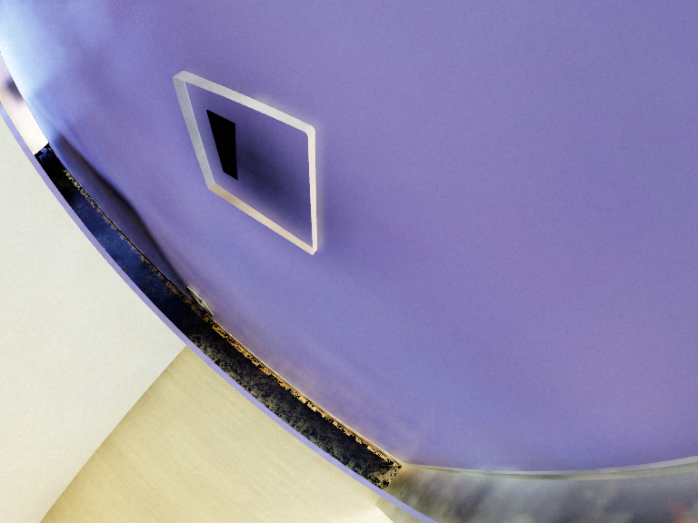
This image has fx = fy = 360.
The distance from the camera to the surface at (350,241) is 246 mm.
The camera sees the surface at (282,314) at a depth of 518 mm.
The segment joining the surface at (203,271) and the surface at (15,468) has a length of 997 mm.
The segment joining the surface at (350,241) and the surface at (126,241) has a length of 1673 mm.
